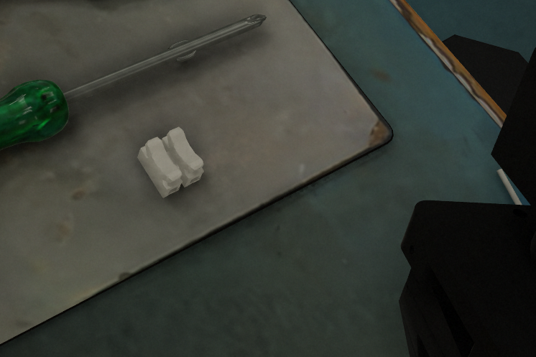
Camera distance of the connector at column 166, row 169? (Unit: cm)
32.0 centimeters

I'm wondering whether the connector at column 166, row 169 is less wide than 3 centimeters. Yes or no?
yes

